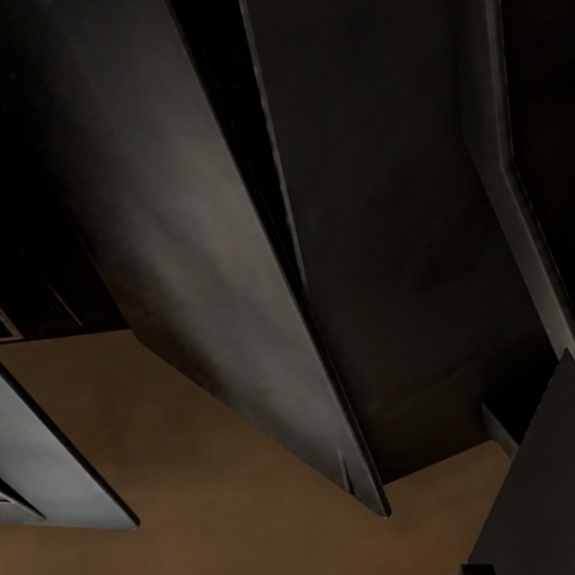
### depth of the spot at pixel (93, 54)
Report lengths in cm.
20.1 centimetres

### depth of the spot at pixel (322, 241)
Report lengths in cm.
21.7 centimetres

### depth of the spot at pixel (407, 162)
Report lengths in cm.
20.8 centimetres

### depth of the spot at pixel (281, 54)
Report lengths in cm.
17.6 centimetres

